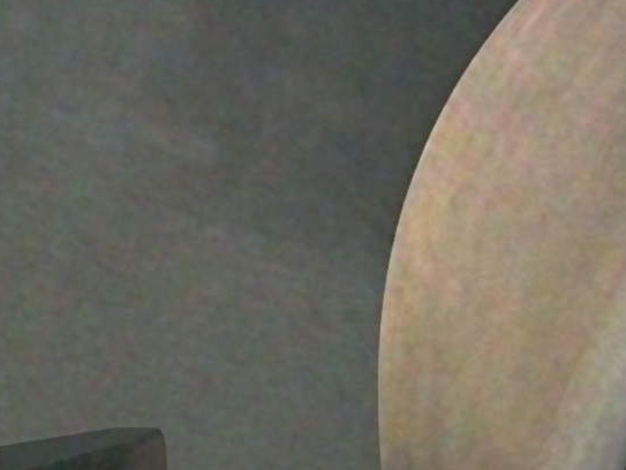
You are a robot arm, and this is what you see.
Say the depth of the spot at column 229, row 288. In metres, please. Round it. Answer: 0.16 metres
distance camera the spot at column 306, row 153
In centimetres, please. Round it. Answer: 15 centimetres
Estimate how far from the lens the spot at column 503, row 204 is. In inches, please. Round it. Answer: 3 inches
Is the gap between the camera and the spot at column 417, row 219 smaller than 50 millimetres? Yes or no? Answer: No
